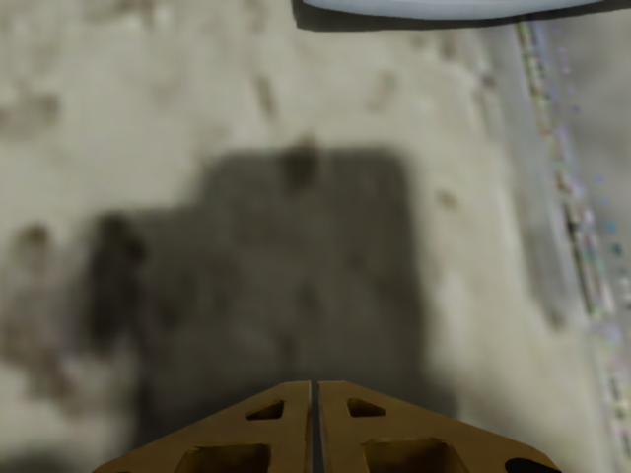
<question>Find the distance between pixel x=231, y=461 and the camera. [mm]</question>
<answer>72 mm.</answer>
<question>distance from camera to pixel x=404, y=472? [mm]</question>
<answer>73 mm.</answer>
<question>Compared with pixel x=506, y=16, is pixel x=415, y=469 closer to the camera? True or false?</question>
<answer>True.</answer>
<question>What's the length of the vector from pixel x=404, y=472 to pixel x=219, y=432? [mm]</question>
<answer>25 mm.</answer>
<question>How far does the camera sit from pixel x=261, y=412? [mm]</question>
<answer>81 mm.</answer>
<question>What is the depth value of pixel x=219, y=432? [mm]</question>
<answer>73 mm.</answer>
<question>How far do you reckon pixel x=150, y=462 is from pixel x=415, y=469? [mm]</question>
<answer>34 mm.</answer>
